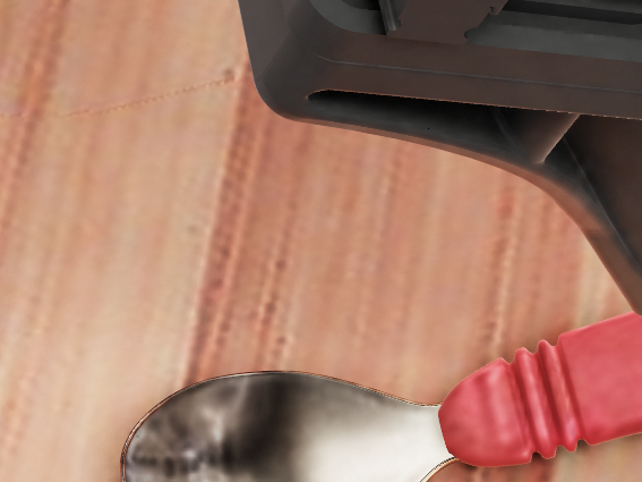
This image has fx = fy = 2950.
Please identify which of the spot at 368,61 and the spot at 383,261 is nearest the camera. Return JSON.
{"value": "spot at 368,61"}
Is the spot at 622,103 or the spot at 181,378 the nearer one? Return JSON.
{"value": "spot at 622,103"}
Guess how far the spot at 634,322 is from the lens. [cm] Return JSON.
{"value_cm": 45.3}
What distance is the spot at 351,236 from the camera at in cm? Return JSON.
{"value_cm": 48.3}
How far is the spot at 519,411 from me, looking through this camera in cm? Return JSON.
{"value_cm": 45.3}
For the log: distance between the spot at 383,261 and the spot at 634,322 in cm? Return JSON.
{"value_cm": 4.7}
Measure how far the spot at 351,236 and the spot at 622,103 are from each other. [cm] Return JSON.
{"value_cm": 17.3}
